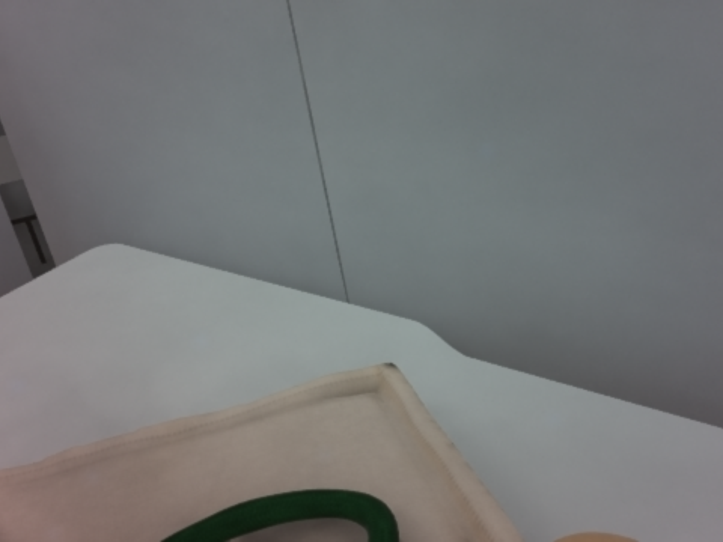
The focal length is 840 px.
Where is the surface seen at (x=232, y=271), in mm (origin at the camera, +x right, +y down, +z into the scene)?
(-113, 1, 735)

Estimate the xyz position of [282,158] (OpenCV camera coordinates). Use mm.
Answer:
(-59, -84, 624)

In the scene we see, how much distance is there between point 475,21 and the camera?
1.532 ft

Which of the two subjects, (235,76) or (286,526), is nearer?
(286,526)

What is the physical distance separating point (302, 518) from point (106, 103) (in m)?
0.502

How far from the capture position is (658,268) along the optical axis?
0.466 m

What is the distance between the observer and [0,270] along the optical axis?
0.907 metres

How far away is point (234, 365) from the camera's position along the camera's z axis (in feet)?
1.941

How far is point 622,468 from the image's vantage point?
440 millimetres

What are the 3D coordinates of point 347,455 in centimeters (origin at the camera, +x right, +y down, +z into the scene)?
(-0.7, 8.9, 40.2)

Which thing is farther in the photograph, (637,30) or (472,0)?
(472,0)

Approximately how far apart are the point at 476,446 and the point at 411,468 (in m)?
0.097

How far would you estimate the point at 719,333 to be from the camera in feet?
1.512

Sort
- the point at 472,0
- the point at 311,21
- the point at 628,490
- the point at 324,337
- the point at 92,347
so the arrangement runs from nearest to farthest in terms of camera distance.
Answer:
the point at 628,490 < the point at 472,0 < the point at 311,21 < the point at 324,337 < the point at 92,347

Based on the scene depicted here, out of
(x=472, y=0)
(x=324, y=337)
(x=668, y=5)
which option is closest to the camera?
(x=668, y=5)

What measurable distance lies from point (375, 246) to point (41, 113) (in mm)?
407

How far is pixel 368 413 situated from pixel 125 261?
0.425 m

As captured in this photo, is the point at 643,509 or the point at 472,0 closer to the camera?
the point at 643,509

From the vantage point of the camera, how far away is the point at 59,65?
75.4 centimetres

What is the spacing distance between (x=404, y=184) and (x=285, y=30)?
13.1 cm

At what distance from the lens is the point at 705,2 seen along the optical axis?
386mm

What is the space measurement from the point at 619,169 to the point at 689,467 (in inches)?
6.33

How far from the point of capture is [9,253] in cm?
91.8
